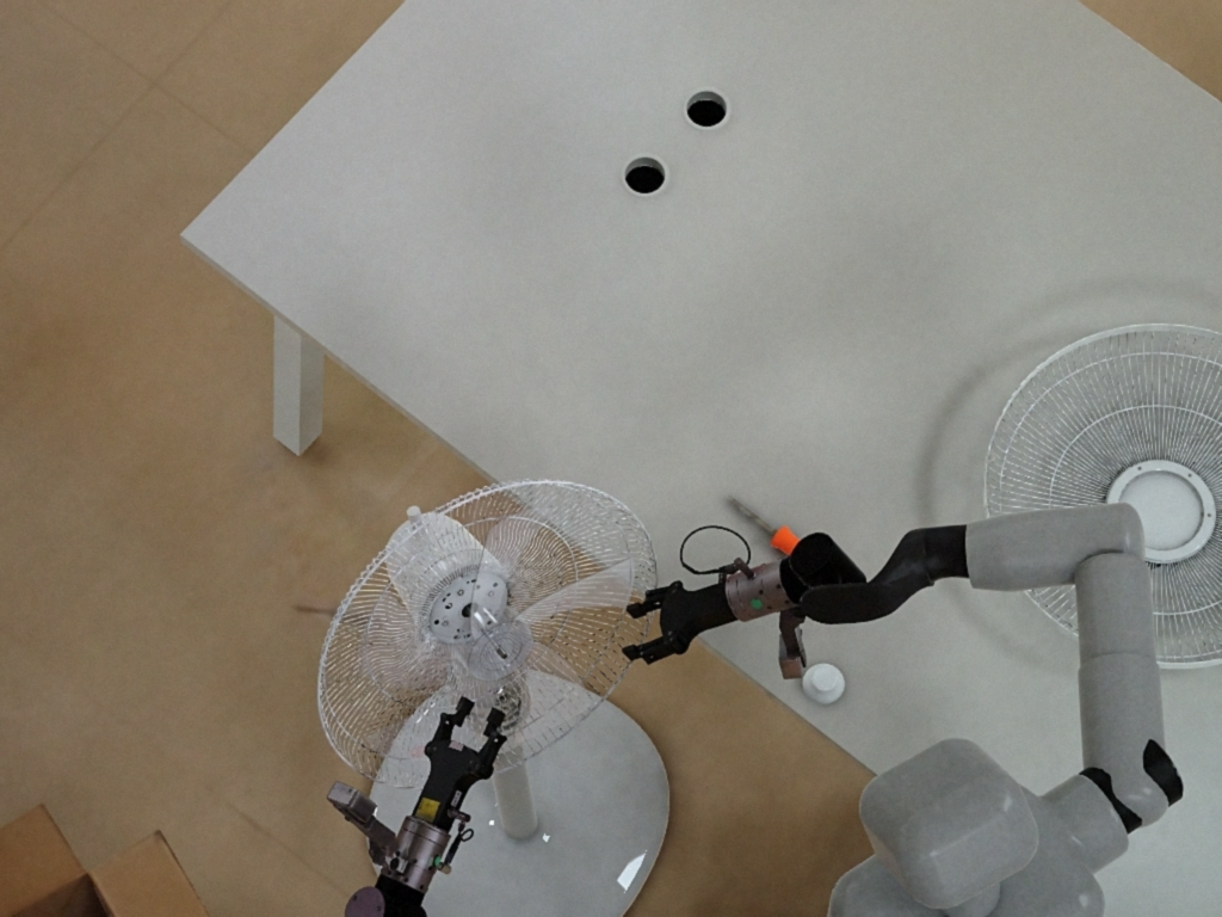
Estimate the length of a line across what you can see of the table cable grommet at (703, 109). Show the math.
Physical span ≈ 6.4 cm
Edge pixels: (681, 109), (731, 109)
Apparent span = 731 - 681 = 50 px
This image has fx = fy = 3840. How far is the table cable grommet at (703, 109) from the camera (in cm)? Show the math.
Depth = focal length · physical span / apparent span = 3840 · 6.4 / 50 = 491.5 cm
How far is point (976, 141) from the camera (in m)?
4.927
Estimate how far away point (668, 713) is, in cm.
542.9
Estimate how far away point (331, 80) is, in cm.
496.2
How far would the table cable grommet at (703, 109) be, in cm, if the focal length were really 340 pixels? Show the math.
Depth = focal length · physical span / apparent span = 340 · 6.4 / 50 = 43.5 cm
